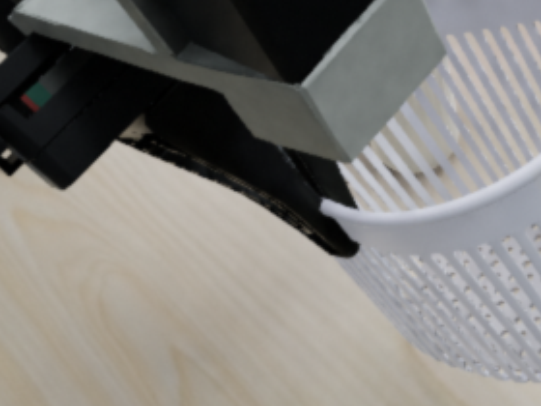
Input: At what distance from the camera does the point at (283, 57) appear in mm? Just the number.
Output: 135
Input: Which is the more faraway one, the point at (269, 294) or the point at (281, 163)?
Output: point at (269, 294)
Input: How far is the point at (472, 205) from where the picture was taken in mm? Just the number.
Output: 202
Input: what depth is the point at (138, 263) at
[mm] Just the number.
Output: 540
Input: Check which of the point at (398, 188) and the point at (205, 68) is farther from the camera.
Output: point at (398, 188)
